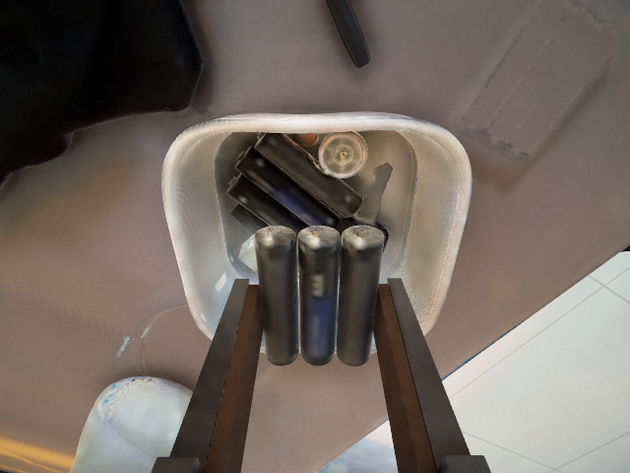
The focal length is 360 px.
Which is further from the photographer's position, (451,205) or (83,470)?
(83,470)

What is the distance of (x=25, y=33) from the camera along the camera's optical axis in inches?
3.94

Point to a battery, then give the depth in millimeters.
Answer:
[350, 198], 133 millimeters

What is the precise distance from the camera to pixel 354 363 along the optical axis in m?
0.104

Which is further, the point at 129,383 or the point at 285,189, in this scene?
the point at 129,383

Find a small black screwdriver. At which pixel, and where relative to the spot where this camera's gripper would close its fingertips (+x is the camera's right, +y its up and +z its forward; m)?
(359, 59), offset (0.013, 0.075, 0.015)

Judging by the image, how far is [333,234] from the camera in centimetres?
8.6

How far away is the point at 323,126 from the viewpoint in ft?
0.294

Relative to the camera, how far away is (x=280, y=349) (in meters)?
0.102

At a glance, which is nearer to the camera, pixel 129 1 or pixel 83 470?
pixel 129 1

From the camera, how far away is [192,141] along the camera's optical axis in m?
0.092

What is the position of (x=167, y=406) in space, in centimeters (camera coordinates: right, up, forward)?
(-7.9, -9.1, 19.4)

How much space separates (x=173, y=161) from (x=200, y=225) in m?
0.031

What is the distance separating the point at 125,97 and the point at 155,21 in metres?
0.023

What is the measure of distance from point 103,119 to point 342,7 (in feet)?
0.272

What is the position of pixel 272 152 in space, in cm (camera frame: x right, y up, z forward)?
(-1.4, 2.9, 12.3)

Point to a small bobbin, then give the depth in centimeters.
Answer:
[351,146], 12.4 centimeters

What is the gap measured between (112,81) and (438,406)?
0.118m

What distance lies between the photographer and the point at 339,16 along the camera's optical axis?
0.357 ft

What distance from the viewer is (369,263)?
0.085 m
